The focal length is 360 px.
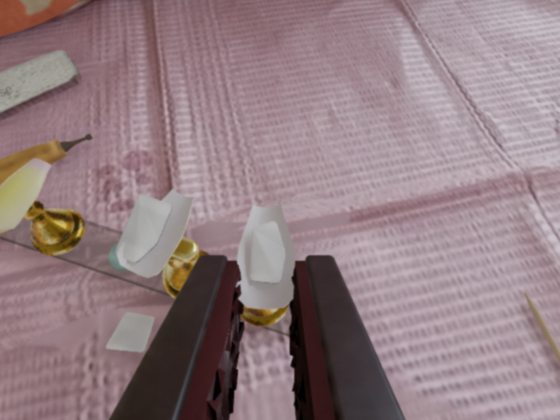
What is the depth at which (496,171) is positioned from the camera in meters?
0.13

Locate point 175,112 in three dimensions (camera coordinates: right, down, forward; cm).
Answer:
(-4.0, -3.8, 14.0)

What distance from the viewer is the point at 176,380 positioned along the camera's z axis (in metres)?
0.04

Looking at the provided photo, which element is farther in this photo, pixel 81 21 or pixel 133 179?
pixel 81 21

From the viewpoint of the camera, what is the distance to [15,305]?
0.10 m

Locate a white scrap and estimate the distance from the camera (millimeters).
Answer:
[141, 327], 100 millimeters

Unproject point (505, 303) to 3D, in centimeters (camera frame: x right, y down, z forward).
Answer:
(6.5, 2.7, 10.6)

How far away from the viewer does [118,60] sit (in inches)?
6.03

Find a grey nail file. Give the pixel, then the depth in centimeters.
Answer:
(16, 98), 13.8 centimeters

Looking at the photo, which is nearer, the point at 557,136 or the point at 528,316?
the point at 528,316

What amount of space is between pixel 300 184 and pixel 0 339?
0.10 m

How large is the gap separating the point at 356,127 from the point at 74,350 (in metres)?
0.12

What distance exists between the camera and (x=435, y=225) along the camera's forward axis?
118 millimetres

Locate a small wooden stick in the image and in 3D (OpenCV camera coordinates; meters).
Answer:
(550, 341), at (0.073, 0.036, 0.100)

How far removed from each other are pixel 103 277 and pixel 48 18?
131 millimetres

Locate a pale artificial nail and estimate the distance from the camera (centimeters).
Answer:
(171,243), 7.8 centimeters

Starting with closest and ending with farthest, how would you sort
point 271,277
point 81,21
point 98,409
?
point 271,277 → point 98,409 → point 81,21

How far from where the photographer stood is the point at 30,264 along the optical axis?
110 millimetres

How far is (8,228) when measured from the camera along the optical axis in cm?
8.5

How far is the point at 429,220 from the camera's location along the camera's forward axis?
0.390 ft

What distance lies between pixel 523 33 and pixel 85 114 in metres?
0.19
